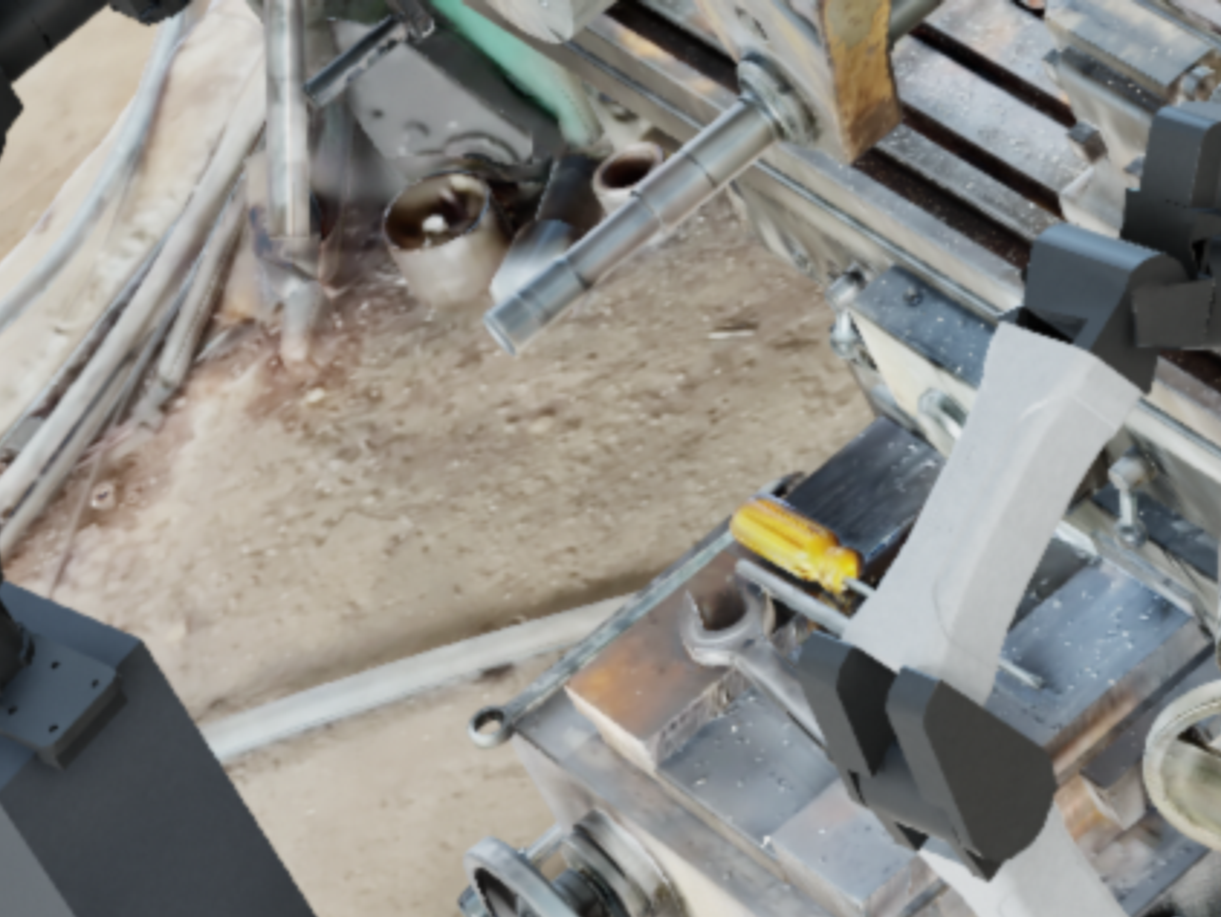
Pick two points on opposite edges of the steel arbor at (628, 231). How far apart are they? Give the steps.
Physical size ≈ 21.2 cm
Opposite edges: (497, 343), (771, 110)
Size in pixels = √((771 - 497)² + (343 - 110)²) = 360 px
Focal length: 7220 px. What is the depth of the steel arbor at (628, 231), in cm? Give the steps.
Distance from the camera = focal length · physical size / size in pixels = 7220 · 21.2 / 360 = 425.2 cm
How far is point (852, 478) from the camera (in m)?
4.55
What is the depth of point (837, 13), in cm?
406.7
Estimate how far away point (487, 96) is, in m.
6.41
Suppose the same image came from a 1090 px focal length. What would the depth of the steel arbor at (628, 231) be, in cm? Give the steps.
Distance from the camera = focal length · physical size / size in pixels = 1090 · 21.2 / 360 = 64.2 cm
